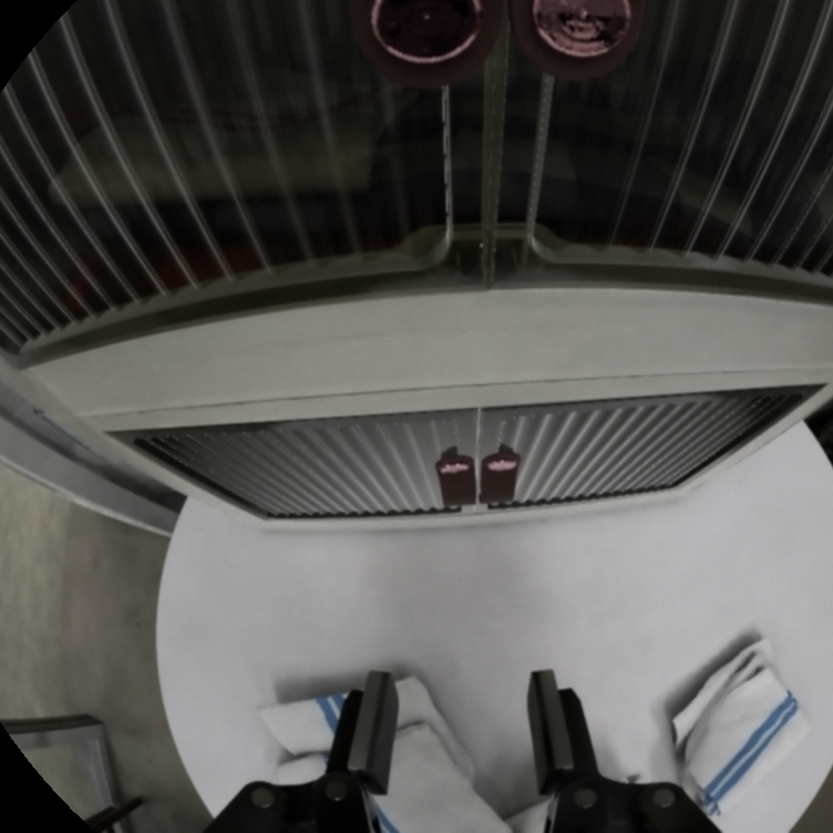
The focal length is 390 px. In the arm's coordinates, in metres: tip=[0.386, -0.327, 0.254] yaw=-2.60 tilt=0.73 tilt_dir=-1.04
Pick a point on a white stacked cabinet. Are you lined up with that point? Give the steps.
White stacked cabinet: pixel (388, 434)
Going straight down, the gripper lands at: (468, 623)
Gap right in the picture ≈ -0.035 m
Gap up in the picture ≈ 0.099 m
Picture right, in the arm's axes = (cos(yaw), sin(yaw)) = (cos(-2.60), sin(-2.60)) = (-0.857, -0.516)
Picture up, in the arm's axes = (-sin(yaw), cos(yaw)) = (0.516, -0.857)
Move = gap right × picture right + gap up × picture up = -0.035 × (-0.857, -0.516) + 0.099 × (0.516, -0.857) = (0.081, -0.067) m
Target = tip + move = (0.386, -0.327) + (0.081, -0.067) = (0.467, -0.394) m
Distance to move = √(0.081² + (-0.067)²) = 0.105 m
Lined up (within 0.02 m)? 0.105 ≥ 0.02, so no
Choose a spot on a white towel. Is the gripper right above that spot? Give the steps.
White towel: pixel (736, 751)
Going straight down, the gripper lands at: (468, 623)
Gap right in the picture ≈ 0.253 m
Gap up in the picture ≈ -0.166 m
Picture right, in the arm's axes = (cos(yaw), sin(yaw)) = (cos(-2.60), sin(-2.60)) = (-0.857, -0.516)
Picture up, in the arm's axes = (-sin(yaw), cos(yaw)) = (0.516, -0.857)
Move = gap right × picture right + gap up × picture up = 0.253 × (-0.857, -0.516) + (-0.166) × (0.516, -0.857) = (-0.302, 0.012) m
Target = tip + move = (0.386, -0.327) + (-0.302, 0.012) = (0.084, -0.315) m
Distance to move = √((-0.302)² + 0.012²) = 0.302 m
Lined up (within 0.02 m)? 0.302 ≥ 0.02, so no
